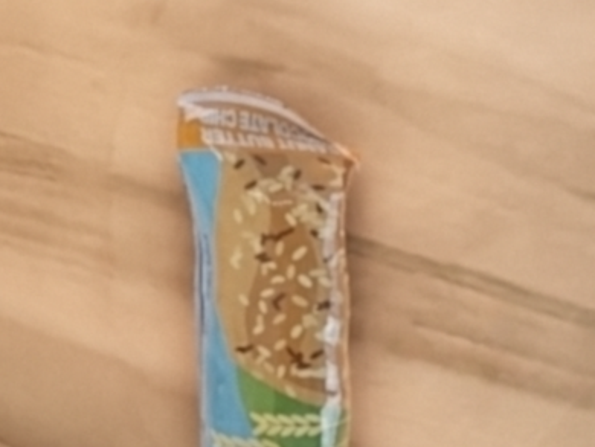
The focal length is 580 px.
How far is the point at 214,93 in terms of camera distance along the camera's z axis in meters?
0.107

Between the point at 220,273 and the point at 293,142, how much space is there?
30 mm

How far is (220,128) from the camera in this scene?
112 mm

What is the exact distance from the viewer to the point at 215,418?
10.9 cm

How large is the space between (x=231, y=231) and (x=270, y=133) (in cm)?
2.2

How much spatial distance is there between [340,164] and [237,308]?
0.035 metres

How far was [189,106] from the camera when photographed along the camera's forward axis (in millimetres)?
108

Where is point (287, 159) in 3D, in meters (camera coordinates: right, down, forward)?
(-0.002, -0.012, 0.112)

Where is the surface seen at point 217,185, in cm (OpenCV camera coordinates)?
(-1.5, -0.7, 10.9)

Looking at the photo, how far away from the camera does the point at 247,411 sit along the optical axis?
0.347 feet

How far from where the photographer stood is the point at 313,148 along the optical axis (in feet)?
0.381

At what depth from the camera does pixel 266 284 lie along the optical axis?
107 millimetres

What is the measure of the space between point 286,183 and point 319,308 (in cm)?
2.4

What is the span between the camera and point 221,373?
11.0cm

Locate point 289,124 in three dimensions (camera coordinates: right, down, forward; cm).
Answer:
(-0.2, -2.0, 11.8)

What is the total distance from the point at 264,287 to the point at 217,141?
0.097 ft

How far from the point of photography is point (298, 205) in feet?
0.348
